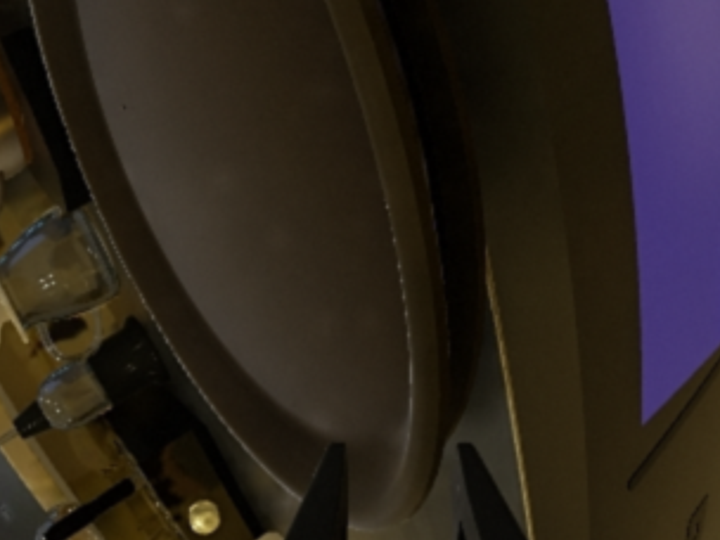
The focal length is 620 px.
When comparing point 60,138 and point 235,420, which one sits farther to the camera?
point 60,138

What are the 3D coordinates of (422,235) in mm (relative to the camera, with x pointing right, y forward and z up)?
(10, 102, 6)

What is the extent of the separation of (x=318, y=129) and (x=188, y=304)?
23.8 centimetres

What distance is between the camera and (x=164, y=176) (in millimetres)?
296

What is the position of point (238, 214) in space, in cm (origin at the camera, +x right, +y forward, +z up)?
(-4.6, 23.2, 2.1)

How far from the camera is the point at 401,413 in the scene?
0.19 metres

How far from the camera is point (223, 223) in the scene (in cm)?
25.1

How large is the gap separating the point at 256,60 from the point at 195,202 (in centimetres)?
11.7

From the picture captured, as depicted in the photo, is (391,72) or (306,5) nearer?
(391,72)

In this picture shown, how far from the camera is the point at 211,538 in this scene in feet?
2.07

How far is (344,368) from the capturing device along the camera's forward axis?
21.3 cm

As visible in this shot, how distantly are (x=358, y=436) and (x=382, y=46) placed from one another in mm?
173

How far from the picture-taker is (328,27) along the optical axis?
13.3 cm

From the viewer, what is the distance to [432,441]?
0.13 metres

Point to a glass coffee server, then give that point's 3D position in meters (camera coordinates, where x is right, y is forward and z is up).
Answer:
(55,275), at (-0.287, 0.539, -0.002)

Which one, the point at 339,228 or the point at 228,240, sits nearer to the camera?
the point at 339,228

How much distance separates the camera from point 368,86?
0.307 feet

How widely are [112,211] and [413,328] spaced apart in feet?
1.04
